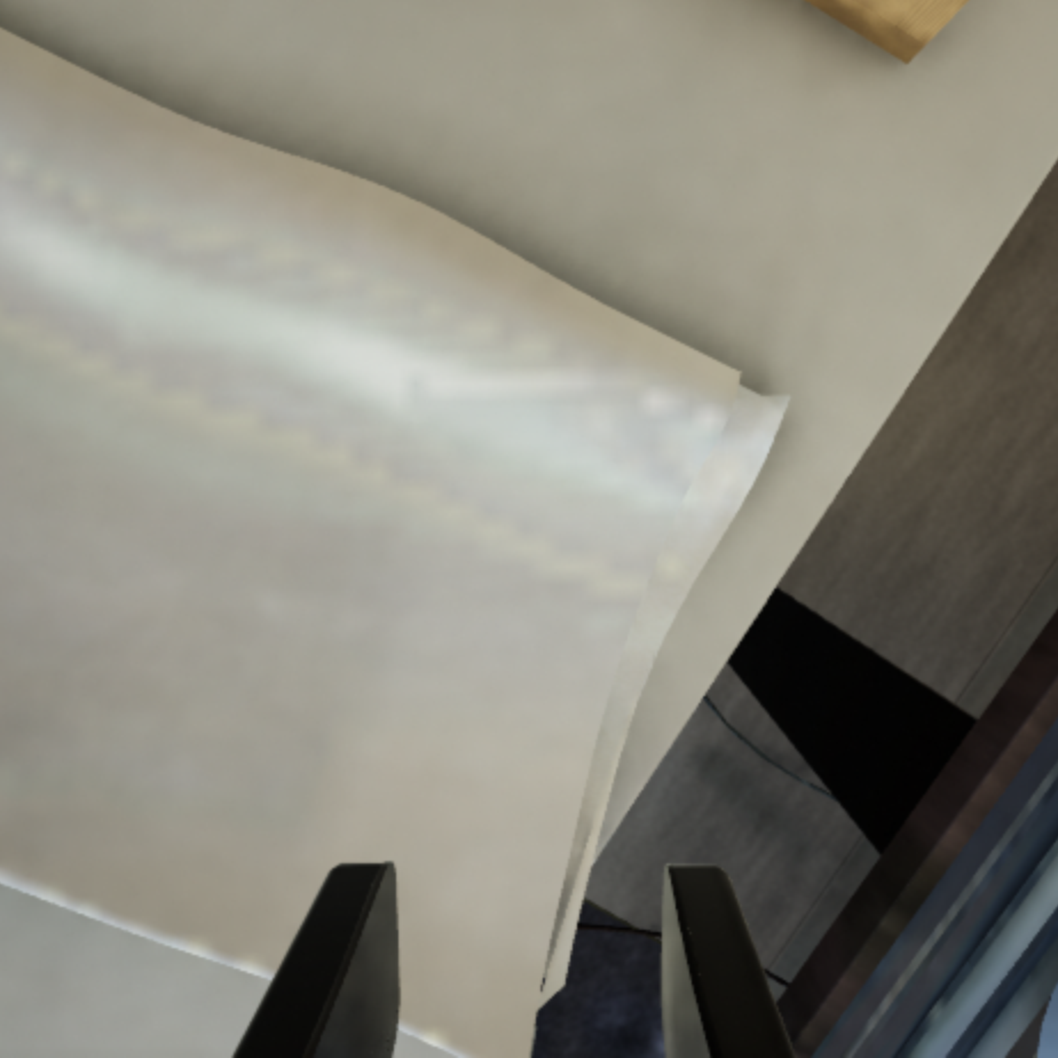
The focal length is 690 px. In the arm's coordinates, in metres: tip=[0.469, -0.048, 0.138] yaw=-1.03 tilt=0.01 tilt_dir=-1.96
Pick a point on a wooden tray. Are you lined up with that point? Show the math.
Wooden tray: at (850, 8)
Spot straight below the gripper: (543, 672)
Error right in the image ≈ 0.068 m
Error up in the image ≈ 0.150 m
Image right, in the arm's axes = (cos(yaw), sin(yaw)) = (cos(-1.03), sin(-1.03)) = (0.515, -0.857)
Image up, in the arm's axes = (-sin(yaw), cos(yaw)) = (0.857, 0.515)
Move = error right × image right + error up × image up = 0.068 × (0.515, -0.857) + 0.150 × (0.857, 0.515) = (0.164, 0.019) m
Goal = tip + move = (0.469, -0.048) + (0.164, 0.019) = (0.633, -0.029) m
Distance to move = √(0.164² + 0.019²) = 0.165 m
Lined up (within 0.02 m)? 0.165 ≥ 0.02, so no
